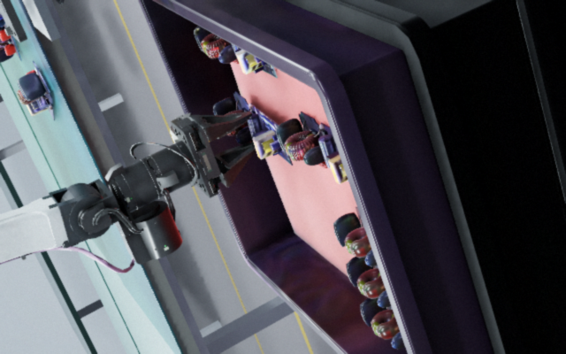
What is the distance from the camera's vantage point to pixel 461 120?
3.757ft

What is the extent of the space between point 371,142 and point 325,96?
0.084 metres

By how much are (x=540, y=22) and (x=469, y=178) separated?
17.1 centimetres

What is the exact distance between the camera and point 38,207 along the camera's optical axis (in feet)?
4.721

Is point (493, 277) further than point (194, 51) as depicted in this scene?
No

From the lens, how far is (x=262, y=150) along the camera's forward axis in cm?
148.5

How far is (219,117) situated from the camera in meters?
1.521

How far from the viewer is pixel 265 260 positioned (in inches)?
68.41

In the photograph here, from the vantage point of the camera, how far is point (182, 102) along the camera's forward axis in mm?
1648

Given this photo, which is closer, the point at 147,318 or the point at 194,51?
the point at 194,51

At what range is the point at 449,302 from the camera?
121.6cm

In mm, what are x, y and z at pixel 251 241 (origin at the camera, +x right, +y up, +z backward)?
(-49, -100, -1764)

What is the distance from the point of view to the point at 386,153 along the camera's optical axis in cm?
112.3

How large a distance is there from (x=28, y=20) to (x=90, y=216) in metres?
0.339

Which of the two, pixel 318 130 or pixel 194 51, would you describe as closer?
pixel 318 130

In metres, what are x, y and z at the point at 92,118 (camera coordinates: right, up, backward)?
(-0.285, 0.088, -1.682)

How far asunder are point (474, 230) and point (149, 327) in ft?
3.645

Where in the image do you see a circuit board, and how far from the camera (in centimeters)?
[28,88], 172.4 centimeters
